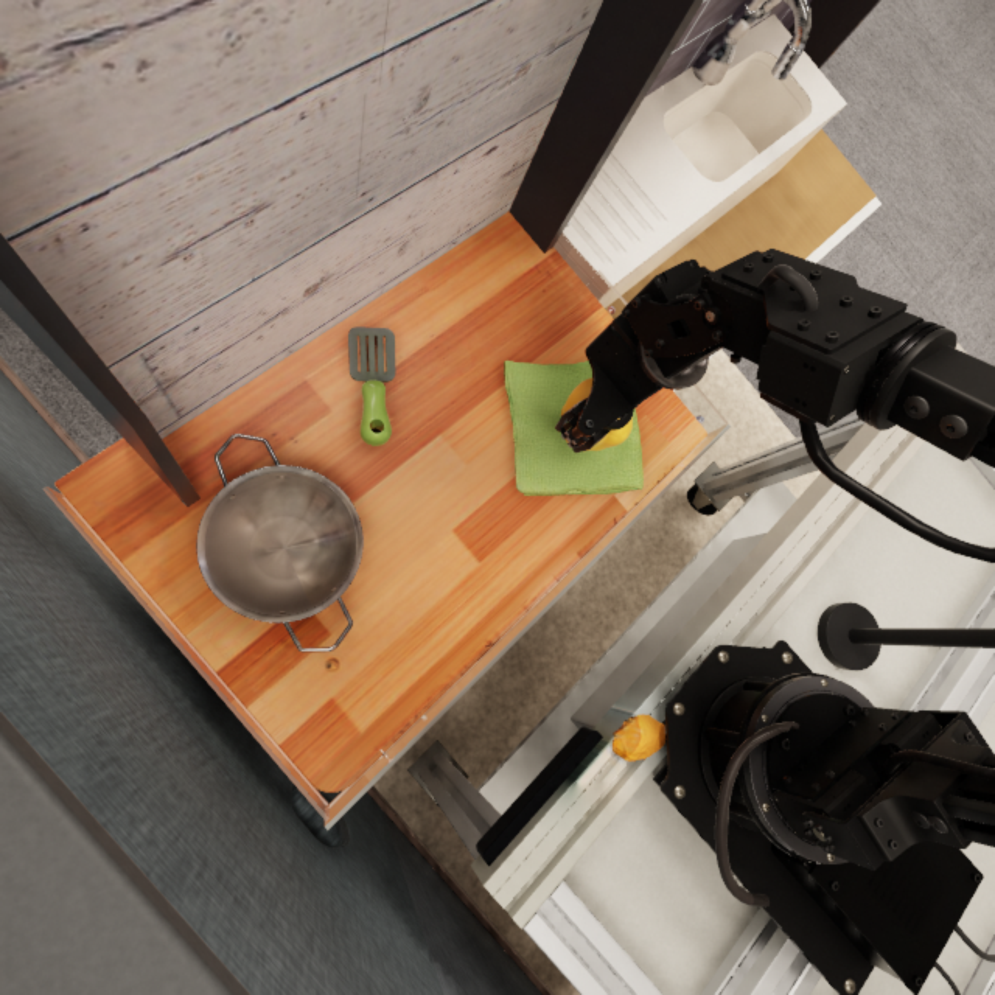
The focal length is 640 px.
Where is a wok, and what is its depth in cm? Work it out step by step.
Pixel: (310, 540)
Endpoints: (237, 613), (324, 475)
Span in the image = sqrt((324 - 237)^2 + (613 - 475)^2) = 163 px
Actual span ≈ 10.0 cm
Depth = focal length * actual span / span in the image = 640 * 10.0 / 163 = 39.3 cm
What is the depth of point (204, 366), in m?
0.380
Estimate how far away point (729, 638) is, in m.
0.506
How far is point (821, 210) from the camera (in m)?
0.732
